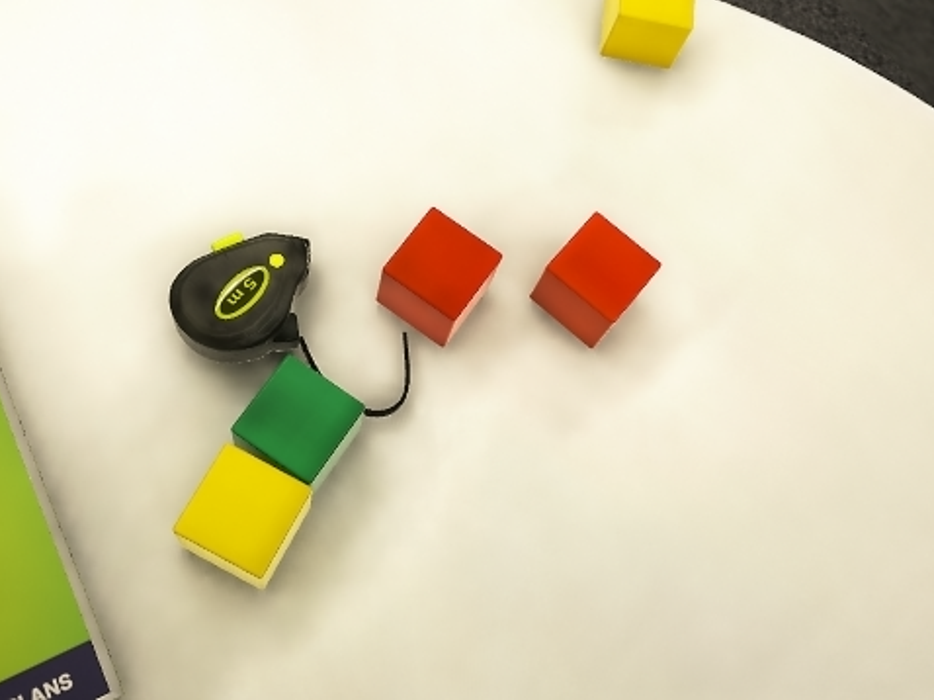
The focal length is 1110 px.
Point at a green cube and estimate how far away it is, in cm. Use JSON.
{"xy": [272, 425], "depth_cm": 56.5}
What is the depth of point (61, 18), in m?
0.69
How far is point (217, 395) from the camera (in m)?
0.62
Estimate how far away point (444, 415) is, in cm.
63.3
